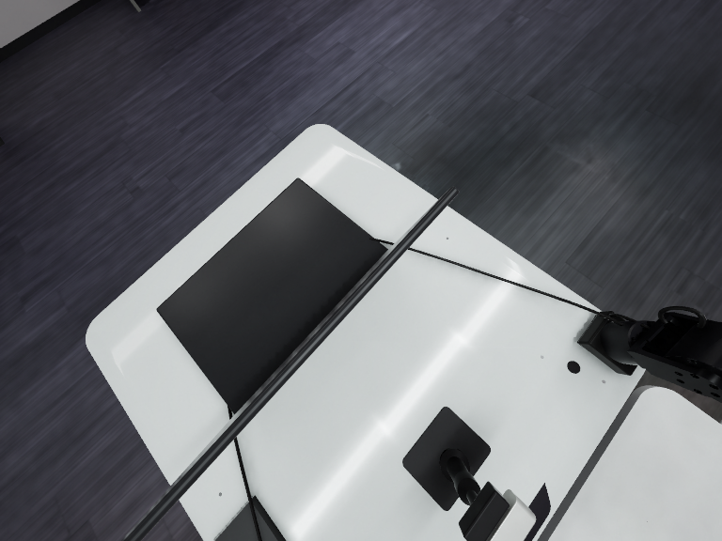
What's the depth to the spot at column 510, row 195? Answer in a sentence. The spot at column 510, row 195 sits 1274 mm from the camera.
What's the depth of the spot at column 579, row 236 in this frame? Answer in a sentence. Along the camera's viewing axis, the spot at column 579, row 236 is 1178 mm out.
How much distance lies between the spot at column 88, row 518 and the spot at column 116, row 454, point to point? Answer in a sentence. The spot at column 116, row 454 lies at a distance from the spot at column 88, row 518 of about 247 mm.
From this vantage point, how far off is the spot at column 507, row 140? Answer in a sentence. From the viewpoint of this photo, the spot at column 507, row 140 is 1376 mm away.
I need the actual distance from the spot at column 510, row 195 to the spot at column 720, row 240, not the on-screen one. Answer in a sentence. The segment joining the spot at column 510, row 195 and the spot at column 720, row 240 has a length of 958 mm.
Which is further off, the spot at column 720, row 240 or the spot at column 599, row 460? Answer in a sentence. Of the spot at column 720, row 240 and the spot at column 599, row 460, the more remote from the camera is the spot at column 720, row 240.
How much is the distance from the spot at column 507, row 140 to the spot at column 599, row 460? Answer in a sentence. distance from the spot at column 507, row 140 to the spot at column 599, row 460 is roughly 1538 mm
